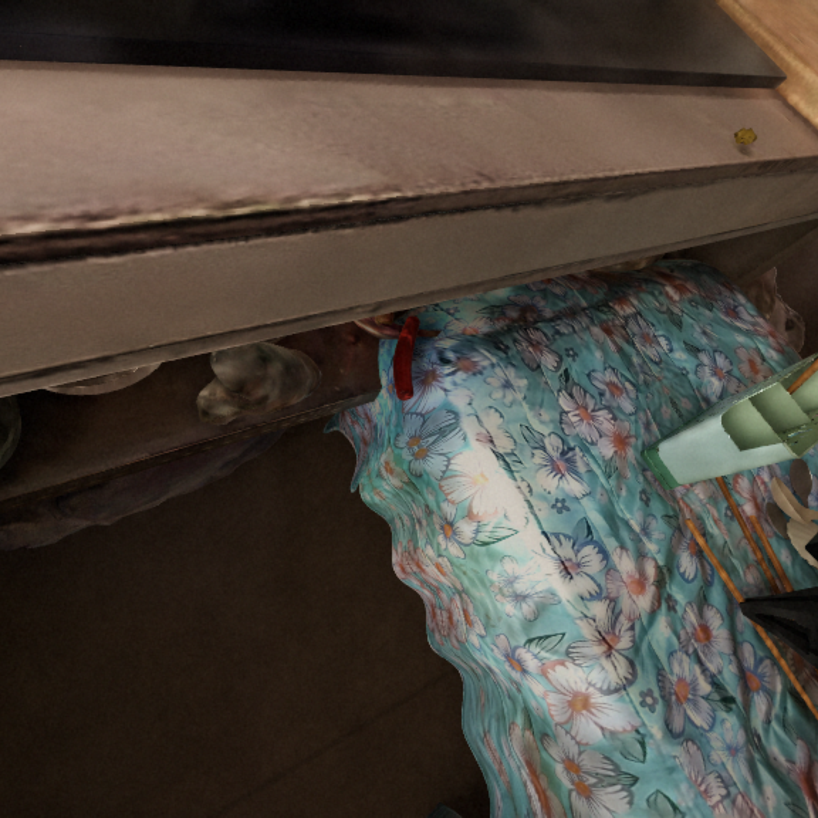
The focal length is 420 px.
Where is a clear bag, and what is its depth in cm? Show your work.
Pixel: (276, 369)
Endpoints: (201, 391), (316, 366)
Span in pixels = √((316 - 201)² + (391 - 366)²) = 118 px
Real span ≈ 14.5 cm
Depth = focal length × real span / span in pixels = 420 × 14.5 / 118 = 51.6 cm
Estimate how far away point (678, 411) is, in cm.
57.2
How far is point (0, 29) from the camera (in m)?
0.128
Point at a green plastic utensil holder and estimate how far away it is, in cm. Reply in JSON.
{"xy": [753, 418], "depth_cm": 46.0}
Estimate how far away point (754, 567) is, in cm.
50.7
